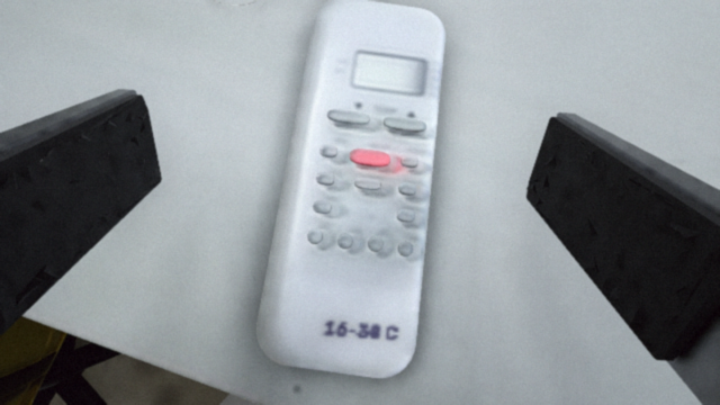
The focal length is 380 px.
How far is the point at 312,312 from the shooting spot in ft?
0.39

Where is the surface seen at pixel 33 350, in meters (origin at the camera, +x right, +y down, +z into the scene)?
(-0.326, 0.148, 0.376)

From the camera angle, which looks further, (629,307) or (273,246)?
(273,246)

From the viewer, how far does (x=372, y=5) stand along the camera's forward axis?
0.479ft

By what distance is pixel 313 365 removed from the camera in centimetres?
11.7

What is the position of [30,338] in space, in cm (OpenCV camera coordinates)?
(-31.9, 13.1, 36.5)

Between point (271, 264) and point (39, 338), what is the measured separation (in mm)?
406

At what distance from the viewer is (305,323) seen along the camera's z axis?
119 millimetres

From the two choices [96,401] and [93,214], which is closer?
[93,214]

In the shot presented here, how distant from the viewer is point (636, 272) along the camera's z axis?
0.197ft

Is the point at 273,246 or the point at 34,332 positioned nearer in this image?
the point at 273,246

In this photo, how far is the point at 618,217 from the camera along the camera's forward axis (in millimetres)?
65

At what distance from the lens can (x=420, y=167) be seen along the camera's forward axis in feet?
0.43

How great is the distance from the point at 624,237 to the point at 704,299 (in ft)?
0.05

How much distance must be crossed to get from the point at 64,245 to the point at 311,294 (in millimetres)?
70

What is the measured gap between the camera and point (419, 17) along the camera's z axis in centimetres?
14.5

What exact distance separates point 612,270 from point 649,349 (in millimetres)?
13
